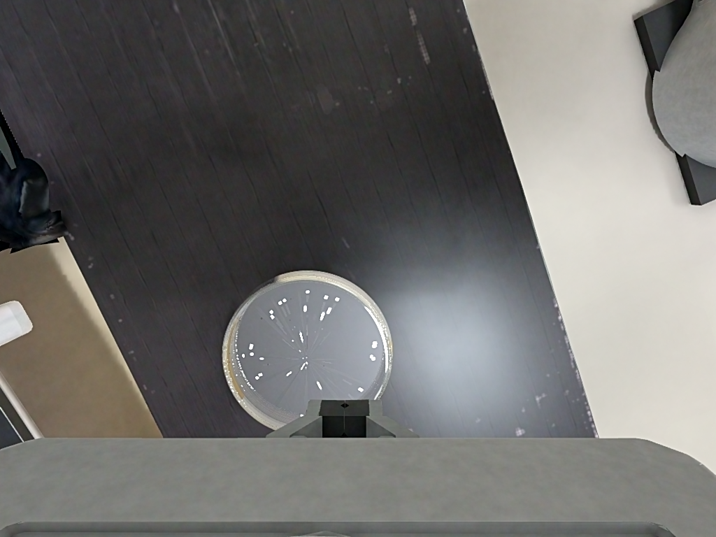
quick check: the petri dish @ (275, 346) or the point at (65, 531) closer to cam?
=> point at (65, 531)
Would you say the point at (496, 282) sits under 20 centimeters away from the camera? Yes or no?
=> no
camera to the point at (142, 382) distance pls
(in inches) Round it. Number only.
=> 11
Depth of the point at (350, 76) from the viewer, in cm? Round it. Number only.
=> 24
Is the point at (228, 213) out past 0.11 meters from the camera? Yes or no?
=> yes
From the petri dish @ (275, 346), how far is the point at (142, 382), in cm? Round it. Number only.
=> 9
